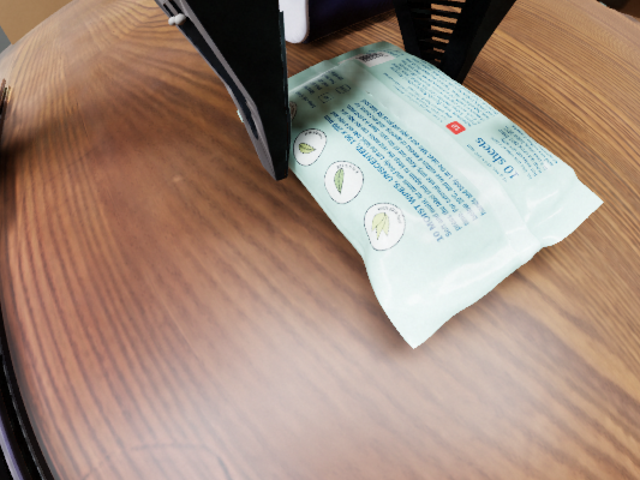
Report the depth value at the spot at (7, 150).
Close to 19.8 centimetres.
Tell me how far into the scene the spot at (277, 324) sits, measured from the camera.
It's roughly 10.9 centimetres from the lens.
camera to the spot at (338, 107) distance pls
Estimated at 10.8 centimetres.
